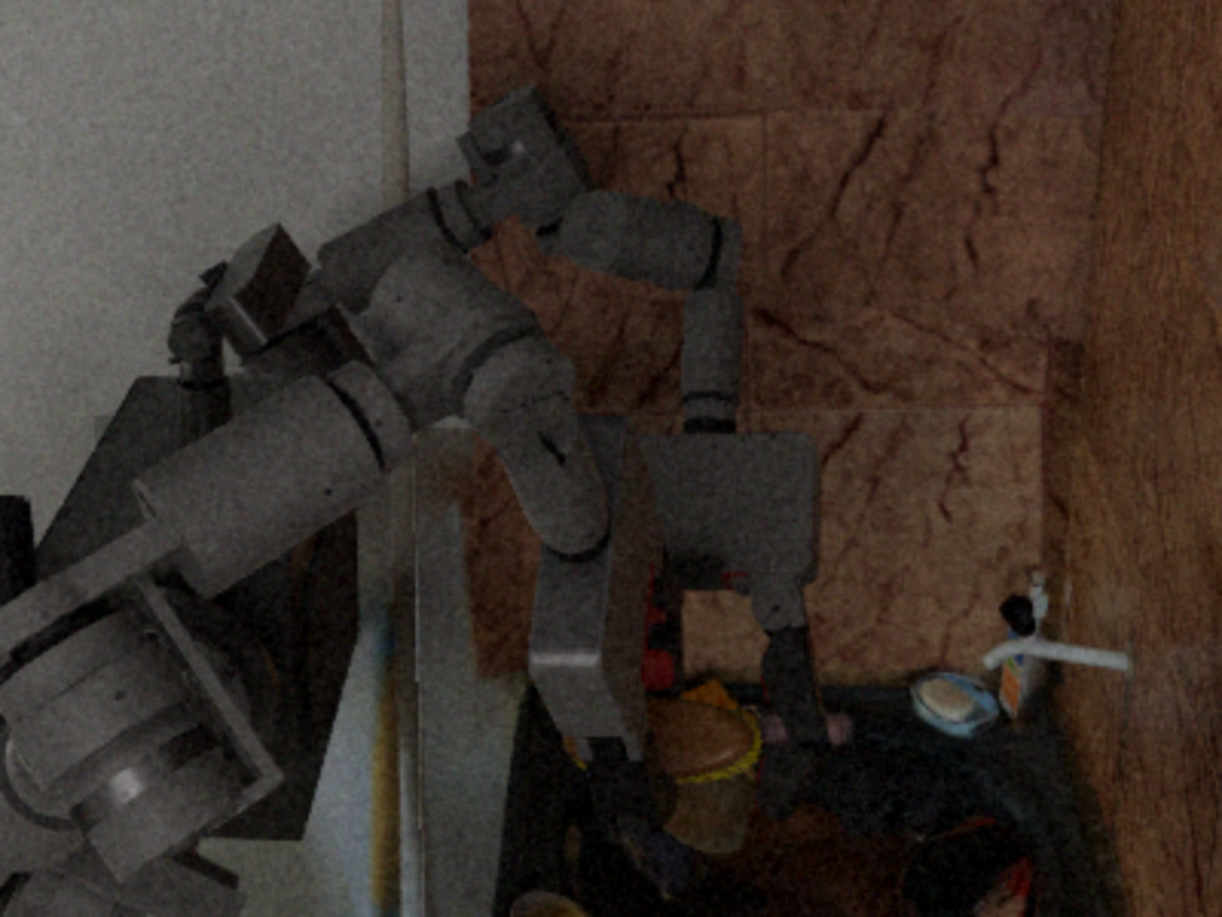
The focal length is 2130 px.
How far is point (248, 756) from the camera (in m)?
1.05
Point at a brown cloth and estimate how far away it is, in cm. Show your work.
Pixel: (811, 854)
Opposite edges: (712, 860), (987, 901)
Size in the image = √((987 - 712)² + (901 - 860)²) = 278 px
True size ≈ 28.1 cm
Distance = focal length × true size / size in the image = 2130 × 28.1 / 278 = 215.3 cm
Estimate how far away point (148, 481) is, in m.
1.06
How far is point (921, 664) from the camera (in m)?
2.35
